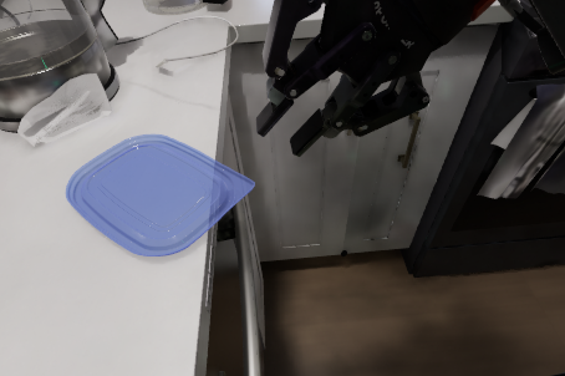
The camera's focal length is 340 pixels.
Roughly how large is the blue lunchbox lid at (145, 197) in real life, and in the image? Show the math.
Physical size ~ 12.2 cm
Edges: (107, 236), (195, 148)
Size in pixels = sqrt((195 - 107)**2 + (236 - 148)**2) = 124 px
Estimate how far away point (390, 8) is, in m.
0.200
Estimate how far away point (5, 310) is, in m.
0.254
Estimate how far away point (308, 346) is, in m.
1.113
